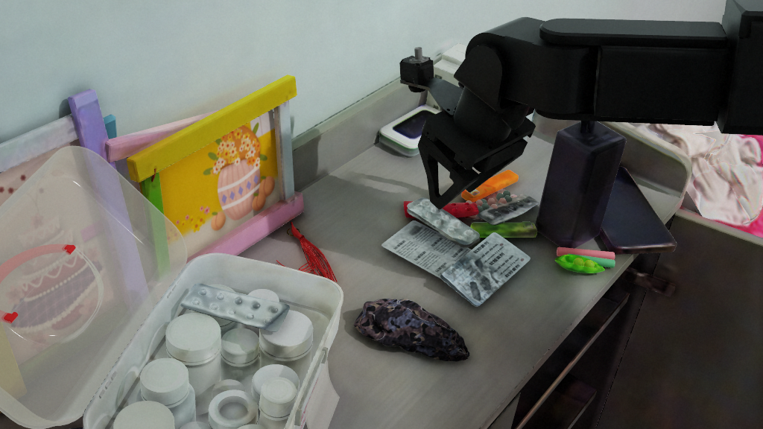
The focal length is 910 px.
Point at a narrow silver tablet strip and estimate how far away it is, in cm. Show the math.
Position in the image: (257, 307)
Endpoints: (187, 294), (284, 319)
Span in pixels = sqrt((284 - 187)^2 + (319 - 294)^2) = 100 px
True span ≈ 8.4 cm
Distance from the camera = focal length * true span / span in pixels = 910 * 8.4 / 100 = 76.4 cm
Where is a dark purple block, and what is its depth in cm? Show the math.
Position in the image: (571, 173)
Endpoints: (546, 174), (610, 193)
Span in pixels = sqrt((610 - 546)^2 + (193 - 174)^2) = 67 px
True span ≈ 7.3 cm
Distance from the camera = focal length * true span / span in pixels = 910 * 7.3 / 67 = 99.1 cm
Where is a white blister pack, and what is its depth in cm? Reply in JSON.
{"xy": [462, 234], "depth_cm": 94.9}
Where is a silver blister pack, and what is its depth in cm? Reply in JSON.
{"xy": [423, 245], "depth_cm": 94.3}
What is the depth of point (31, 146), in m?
0.71
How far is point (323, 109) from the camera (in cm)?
105.2
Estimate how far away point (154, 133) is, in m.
0.79
